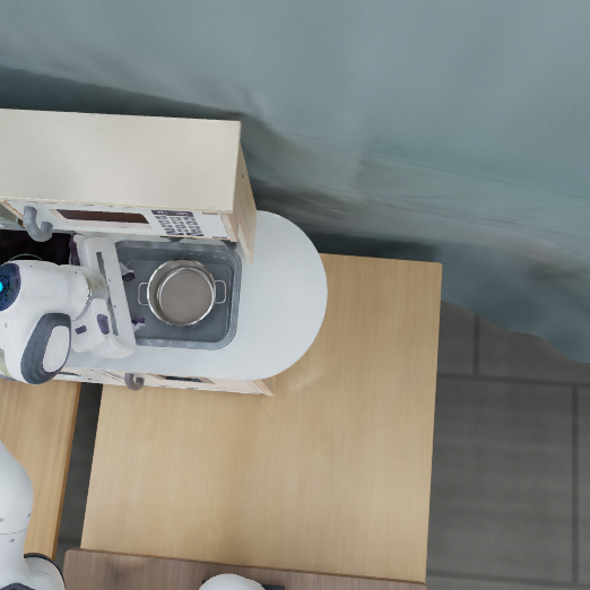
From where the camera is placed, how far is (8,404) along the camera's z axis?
5.901ft

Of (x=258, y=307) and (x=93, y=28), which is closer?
(x=93, y=28)

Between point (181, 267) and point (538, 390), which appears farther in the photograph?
point (538, 390)

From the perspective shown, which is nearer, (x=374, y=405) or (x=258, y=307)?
(x=258, y=307)

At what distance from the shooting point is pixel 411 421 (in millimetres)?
1770

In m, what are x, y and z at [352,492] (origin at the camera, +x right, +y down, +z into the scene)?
(0.126, 0.435, 1.743)

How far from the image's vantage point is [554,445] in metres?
2.46

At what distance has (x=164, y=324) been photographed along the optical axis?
1407 mm

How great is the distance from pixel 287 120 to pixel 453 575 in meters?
1.84

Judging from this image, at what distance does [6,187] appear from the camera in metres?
0.97

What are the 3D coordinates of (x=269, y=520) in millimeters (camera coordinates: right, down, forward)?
(-56, 496, 1735)

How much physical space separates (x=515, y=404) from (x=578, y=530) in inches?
16.29

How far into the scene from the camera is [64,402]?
1796 millimetres

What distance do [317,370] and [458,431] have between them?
86.3cm

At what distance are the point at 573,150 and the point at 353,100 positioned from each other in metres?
0.25

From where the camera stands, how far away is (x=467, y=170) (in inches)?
39.51

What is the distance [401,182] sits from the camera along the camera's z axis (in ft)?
3.87

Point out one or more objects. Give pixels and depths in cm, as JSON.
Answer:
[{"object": "microwave door", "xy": [87, 218], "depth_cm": 106.9}, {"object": "silver metal pot", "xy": [182, 284], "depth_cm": 141.8}]
